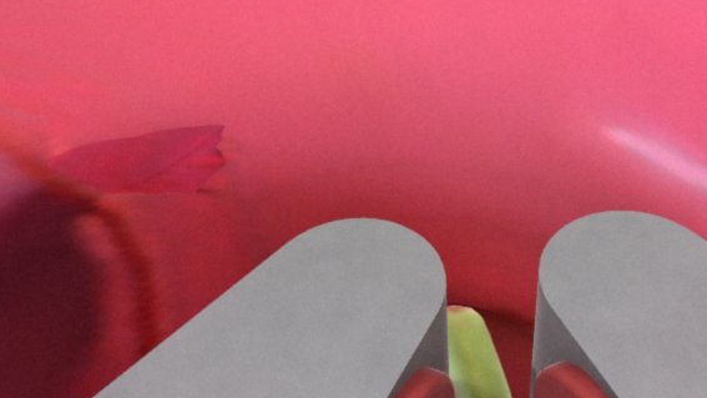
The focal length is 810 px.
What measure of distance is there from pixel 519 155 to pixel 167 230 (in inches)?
3.02

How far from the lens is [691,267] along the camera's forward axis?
0.080 metres

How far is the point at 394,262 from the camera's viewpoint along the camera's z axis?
0.085 metres

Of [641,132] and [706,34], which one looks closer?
[706,34]

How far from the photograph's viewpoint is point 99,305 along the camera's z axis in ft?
0.589

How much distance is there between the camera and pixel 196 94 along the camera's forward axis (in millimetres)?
160

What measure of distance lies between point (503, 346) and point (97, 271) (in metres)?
0.088

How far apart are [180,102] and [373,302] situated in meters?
0.092

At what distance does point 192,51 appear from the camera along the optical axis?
0.153m

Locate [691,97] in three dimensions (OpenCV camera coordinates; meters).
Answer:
(0.056, -0.017, 0.128)

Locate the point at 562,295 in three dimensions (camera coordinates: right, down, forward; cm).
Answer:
(2.1, 1.0, 7.9)

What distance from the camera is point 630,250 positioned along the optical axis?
0.271ft

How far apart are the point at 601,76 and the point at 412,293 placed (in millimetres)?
73

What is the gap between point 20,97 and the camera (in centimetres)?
14.6

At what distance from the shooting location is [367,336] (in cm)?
7.8

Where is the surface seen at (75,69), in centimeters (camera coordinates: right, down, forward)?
(-4.9, -2.3, 14.7)

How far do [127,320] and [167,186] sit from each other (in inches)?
1.32

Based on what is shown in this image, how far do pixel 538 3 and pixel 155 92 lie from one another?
0.074m

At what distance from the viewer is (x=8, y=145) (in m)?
0.151
